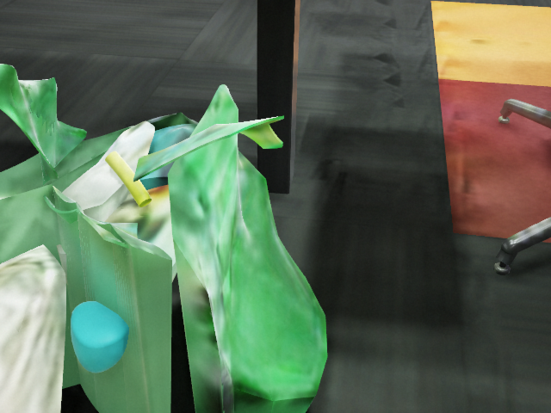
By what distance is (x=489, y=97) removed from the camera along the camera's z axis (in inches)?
55.86

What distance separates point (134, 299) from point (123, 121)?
2.666 feet

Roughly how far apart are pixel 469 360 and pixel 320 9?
1373 mm

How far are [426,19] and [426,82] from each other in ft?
1.48

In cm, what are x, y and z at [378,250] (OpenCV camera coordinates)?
(15.1, 6.5, 97.1)

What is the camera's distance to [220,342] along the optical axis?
2.028 ft

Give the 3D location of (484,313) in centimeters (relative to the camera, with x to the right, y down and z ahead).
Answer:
(27.2, 14.0, 86.1)

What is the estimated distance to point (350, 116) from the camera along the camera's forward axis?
52.79 inches

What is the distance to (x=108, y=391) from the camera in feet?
2.24

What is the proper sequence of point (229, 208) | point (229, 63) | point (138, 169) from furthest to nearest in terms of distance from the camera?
point (229, 63)
point (229, 208)
point (138, 169)

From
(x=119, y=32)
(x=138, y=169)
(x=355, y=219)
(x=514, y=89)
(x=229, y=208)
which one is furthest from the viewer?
(x=119, y=32)

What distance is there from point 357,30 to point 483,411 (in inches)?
49.57

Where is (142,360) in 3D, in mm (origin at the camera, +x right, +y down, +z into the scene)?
(-121, 139, 599)

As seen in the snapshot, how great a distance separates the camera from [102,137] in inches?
29.61

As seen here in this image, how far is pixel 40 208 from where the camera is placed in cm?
65.4

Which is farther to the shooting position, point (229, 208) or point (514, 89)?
point (514, 89)

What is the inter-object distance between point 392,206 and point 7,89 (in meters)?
0.65

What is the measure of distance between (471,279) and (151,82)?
0.87m

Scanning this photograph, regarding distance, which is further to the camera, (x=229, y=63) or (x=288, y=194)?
(x=229, y=63)

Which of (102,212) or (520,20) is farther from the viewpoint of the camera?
(520,20)

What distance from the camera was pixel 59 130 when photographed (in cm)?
70.8

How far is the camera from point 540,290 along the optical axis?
90.0 centimetres

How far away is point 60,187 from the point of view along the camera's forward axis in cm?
72.7
